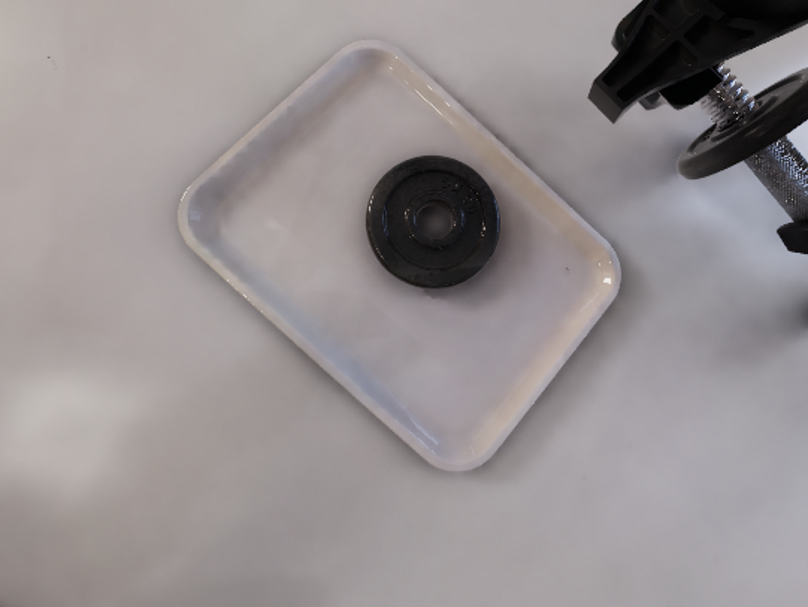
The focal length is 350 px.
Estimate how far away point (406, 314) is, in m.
0.245
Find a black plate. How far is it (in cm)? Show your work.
Location: (438, 189)
Endpoints: (366, 222), (500, 222)
Size in the image = 500 - 366 = 134 px
Actual size ~ 9.1 cm
Depth = focal length * actual size / size in the image = 350 * 9.1 / 134 = 23.8 cm
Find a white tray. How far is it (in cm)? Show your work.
Location: (451, 377)
Endpoints: (263, 119), (549, 382)
Size in the image = sqrt((549 - 263)**2 + (382 - 119)**2) = 389 px
Actual size ~ 26.6 cm
Depth = focal length * actual size / size in the image = 350 * 26.6 / 389 = 23.9 cm
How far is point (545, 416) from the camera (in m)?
0.253
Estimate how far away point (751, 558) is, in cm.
26.1
